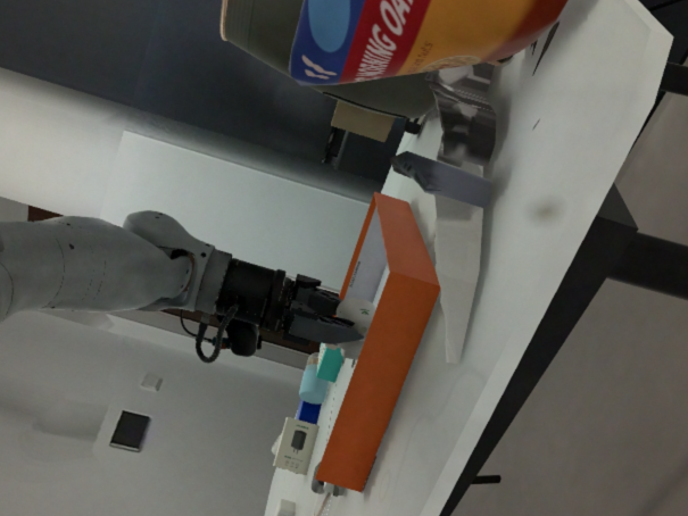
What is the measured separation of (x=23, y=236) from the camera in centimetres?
57.8

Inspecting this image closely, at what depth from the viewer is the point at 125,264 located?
67.7cm

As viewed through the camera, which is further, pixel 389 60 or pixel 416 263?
pixel 416 263

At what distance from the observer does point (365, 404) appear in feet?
2.05

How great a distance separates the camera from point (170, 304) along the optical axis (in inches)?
31.45

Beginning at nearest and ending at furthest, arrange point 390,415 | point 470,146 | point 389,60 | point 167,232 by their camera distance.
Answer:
point 389,60
point 470,146
point 390,415
point 167,232

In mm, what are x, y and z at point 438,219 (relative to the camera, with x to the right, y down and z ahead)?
(71, -29, 526)

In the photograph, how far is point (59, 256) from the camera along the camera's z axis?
60.8cm

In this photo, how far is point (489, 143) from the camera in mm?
571

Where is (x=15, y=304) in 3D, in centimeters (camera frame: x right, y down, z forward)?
(-27.4, 3.8, 56.6)

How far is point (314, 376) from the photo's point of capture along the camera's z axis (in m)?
1.11

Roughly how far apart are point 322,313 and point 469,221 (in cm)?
36.3

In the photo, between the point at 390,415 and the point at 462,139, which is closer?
the point at 462,139

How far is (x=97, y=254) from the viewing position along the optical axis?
648mm

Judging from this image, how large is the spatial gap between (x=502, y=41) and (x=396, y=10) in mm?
78

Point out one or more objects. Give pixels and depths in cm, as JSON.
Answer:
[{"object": "white carton", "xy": [293, 442], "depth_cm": 107.5}, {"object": "light blue toothpick holder", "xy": [316, 392], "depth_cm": 110.0}, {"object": "orange tray", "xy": [376, 267], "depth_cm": 91.6}, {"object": "white charger", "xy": [283, 507], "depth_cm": 106.3}]

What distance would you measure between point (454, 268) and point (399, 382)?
0.16 metres

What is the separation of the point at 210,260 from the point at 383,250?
0.781 feet
